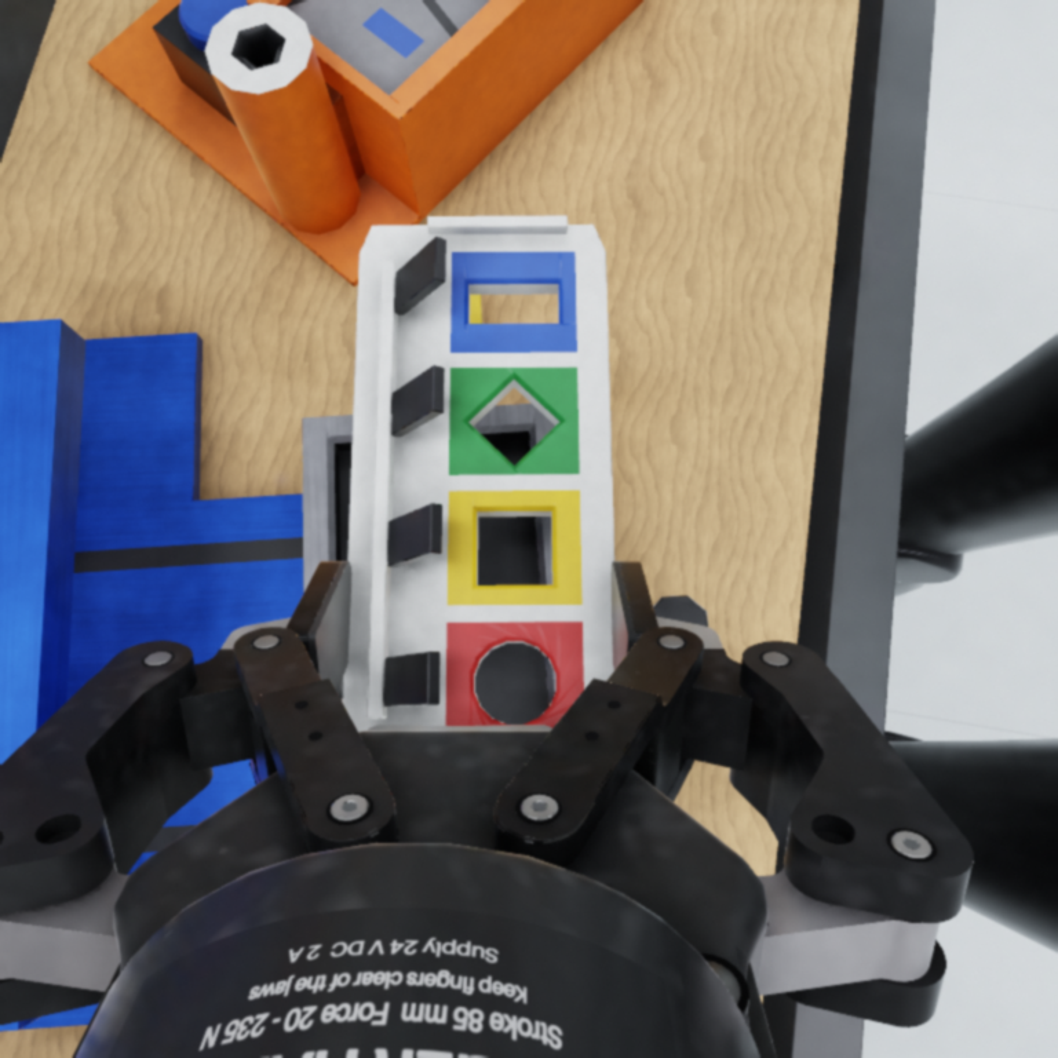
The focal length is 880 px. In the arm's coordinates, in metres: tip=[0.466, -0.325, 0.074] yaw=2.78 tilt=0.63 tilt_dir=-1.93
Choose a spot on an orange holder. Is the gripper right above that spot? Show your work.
Orange holder: pixel (243, 119)
Where the gripper would land: (495, 624)
Gap right in the picture ≈ -0.086 m
Gap up in the picture ≈ 0.167 m
Picture right, in the arm's axes = (cos(yaw), sin(yaw)) = (cos(2.78), sin(2.78)) = (-0.935, 0.354)
Picture up, in the arm's axes = (-sin(yaw), cos(yaw)) = (-0.354, -0.935)
Move = gap right · picture right + gap up · picture up = -0.086 · (-0.935, 0.354) + 0.167 · (-0.354, -0.935) = (0.021, -0.187) m
Target = tip + move = (0.466, -0.325) + (0.021, -0.187) = (0.487, -0.512) m
Length of the move = √(0.021² + (-0.187)²) = 0.188 m
Lined up (within 0.02 m)? 0.188 ≥ 0.02, so no
